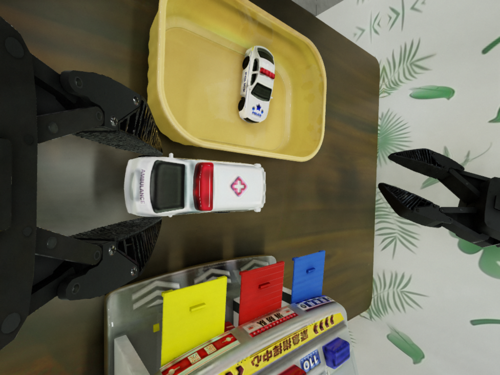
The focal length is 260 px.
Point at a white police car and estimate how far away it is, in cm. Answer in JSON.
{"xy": [252, 95], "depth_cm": 34.3}
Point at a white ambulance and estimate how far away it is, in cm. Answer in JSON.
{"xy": [231, 188], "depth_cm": 19.8}
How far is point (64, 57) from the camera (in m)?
0.236
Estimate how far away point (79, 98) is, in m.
0.109
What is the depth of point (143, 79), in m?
0.280
